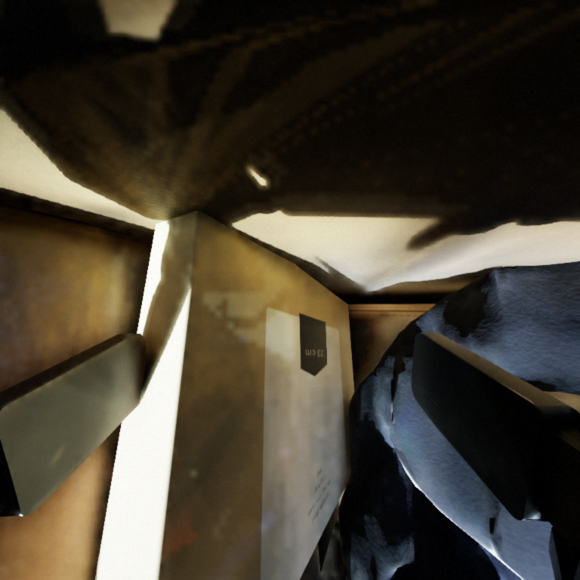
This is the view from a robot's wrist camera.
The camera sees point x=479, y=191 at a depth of 67 mm.
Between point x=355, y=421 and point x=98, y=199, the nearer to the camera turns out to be point x=98, y=199.
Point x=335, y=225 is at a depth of 91 mm.
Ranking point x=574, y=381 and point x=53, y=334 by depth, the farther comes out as point x=574, y=381.
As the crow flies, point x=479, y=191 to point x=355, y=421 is 194 mm.
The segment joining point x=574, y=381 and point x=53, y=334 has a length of 214 mm.
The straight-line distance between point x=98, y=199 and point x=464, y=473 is 211 mm.
